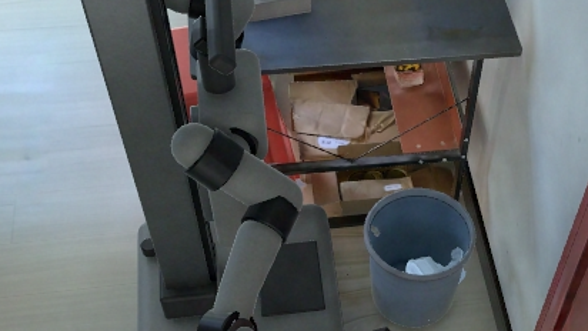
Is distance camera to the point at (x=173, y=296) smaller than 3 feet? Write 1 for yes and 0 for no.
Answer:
0
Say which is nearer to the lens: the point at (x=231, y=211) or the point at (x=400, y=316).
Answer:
point at (x=231, y=211)
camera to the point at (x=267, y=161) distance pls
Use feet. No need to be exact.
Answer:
8
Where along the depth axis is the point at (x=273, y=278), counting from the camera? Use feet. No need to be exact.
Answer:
7
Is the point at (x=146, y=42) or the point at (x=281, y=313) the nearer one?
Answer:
point at (x=146, y=42)
